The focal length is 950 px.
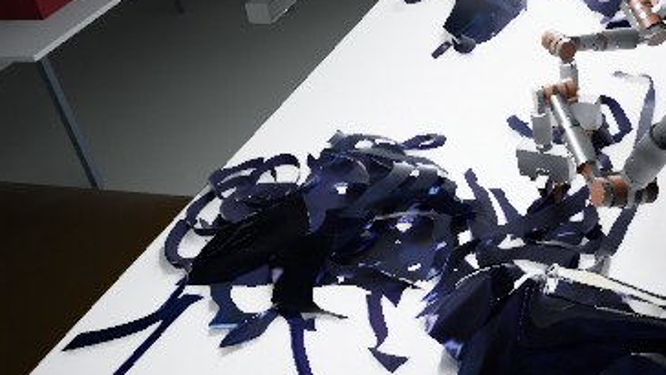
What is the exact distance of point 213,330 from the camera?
2344mm

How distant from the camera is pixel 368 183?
273.0 centimetres

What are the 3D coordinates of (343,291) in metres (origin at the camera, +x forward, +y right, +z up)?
(2.347, 0.027, -0.257)

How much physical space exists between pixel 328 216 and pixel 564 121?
66.5 cm

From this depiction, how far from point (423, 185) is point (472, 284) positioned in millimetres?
468

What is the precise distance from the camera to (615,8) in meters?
3.285

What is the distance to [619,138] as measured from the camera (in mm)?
2626

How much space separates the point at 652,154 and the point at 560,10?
5.305 ft

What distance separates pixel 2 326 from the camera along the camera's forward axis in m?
3.058

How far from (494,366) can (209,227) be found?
107.5cm

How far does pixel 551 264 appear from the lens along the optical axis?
221.1 centimetres

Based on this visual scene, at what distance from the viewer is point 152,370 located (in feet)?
7.453

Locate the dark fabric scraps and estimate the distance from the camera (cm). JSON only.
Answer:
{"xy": [487, 15], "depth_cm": 343.6}

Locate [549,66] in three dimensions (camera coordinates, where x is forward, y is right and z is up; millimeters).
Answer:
(3077, 708, 394)

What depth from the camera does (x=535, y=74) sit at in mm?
3058

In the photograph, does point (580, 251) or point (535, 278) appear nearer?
point (535, 278)
